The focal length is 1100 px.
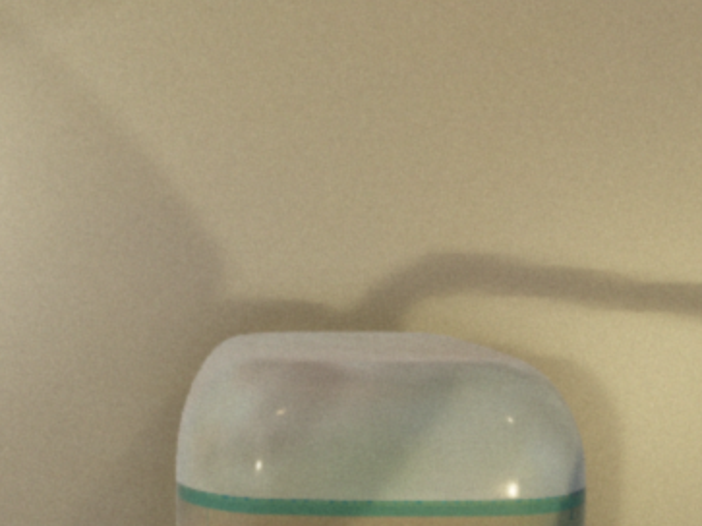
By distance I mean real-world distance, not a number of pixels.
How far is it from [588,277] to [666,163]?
0.77 inches

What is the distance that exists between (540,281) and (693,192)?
0.082ft

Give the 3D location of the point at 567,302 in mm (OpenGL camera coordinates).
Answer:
(31, -6, -162)

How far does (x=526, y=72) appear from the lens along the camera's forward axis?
161mm

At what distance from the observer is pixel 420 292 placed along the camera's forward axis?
159 mm

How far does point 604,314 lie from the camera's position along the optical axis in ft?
0.532

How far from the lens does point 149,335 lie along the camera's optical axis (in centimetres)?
15.5

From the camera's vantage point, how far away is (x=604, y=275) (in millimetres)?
162

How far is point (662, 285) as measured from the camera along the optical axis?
163 mm

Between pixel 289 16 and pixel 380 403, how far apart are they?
7.4cm

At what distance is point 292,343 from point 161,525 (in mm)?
44

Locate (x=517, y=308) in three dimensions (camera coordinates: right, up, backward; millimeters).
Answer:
(24, -7, -161)

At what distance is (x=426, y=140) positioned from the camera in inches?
6.28

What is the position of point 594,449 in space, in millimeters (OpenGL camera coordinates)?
(35, -27, -162)

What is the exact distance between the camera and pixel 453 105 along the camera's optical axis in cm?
16.0

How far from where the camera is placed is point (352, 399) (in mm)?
102
